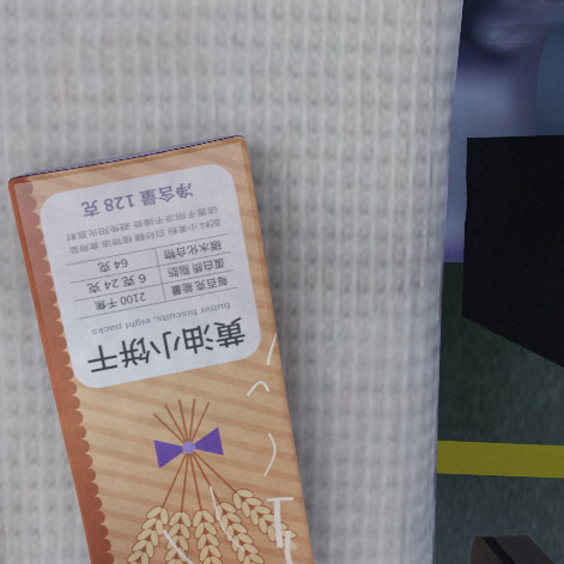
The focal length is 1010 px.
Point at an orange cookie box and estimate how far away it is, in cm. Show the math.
Position in the image: (125, 386)
Opposite edges: (58, 416), (282, 374)
Size in pixels = √((282 - 58)² + (416 - 374)²) = 228 px
Physical size ≈ 8.9 cm
Depth = focal length × physical size / size in pixels = 1010 × 8.9 / 228 = 39.4 cm
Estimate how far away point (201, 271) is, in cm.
38.5
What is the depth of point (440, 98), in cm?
43.2
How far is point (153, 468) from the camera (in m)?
0.398
